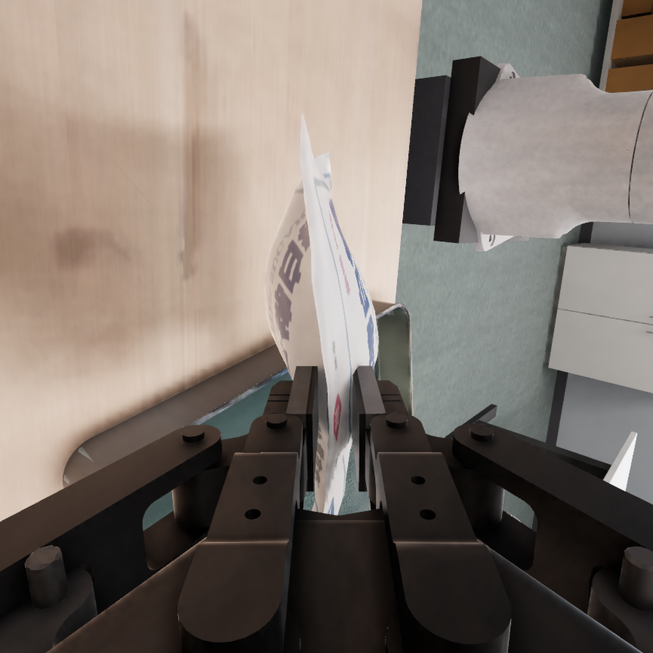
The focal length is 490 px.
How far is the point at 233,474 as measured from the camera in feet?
0.29

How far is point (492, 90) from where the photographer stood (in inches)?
18.31

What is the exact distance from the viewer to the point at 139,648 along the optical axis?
0.203 ft

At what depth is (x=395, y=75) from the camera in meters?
0.39

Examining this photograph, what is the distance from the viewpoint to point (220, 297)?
0.998ft

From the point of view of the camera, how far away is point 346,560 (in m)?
0.08

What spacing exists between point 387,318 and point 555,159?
198mm

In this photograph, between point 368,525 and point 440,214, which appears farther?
point 440,214

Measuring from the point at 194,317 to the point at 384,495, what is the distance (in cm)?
23.0

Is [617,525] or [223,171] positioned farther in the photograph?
[223,171]

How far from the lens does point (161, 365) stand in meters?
0.28

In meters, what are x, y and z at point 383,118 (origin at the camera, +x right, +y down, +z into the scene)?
(0.046, -0.169, 0.393)

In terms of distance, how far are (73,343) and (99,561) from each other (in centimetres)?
17.9

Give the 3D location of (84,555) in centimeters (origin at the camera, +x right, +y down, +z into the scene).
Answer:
(-4.1, 3.9, 8.4)

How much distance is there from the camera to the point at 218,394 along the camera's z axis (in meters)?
0.29

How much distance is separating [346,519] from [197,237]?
22.8 cm

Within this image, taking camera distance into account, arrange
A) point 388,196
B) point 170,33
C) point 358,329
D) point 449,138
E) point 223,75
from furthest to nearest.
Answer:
point 449,138 → point 388,196 → point 223,75 → point 170,33 → point 358,329

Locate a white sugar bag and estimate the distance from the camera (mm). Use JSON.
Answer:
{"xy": [318, 321], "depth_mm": 105}
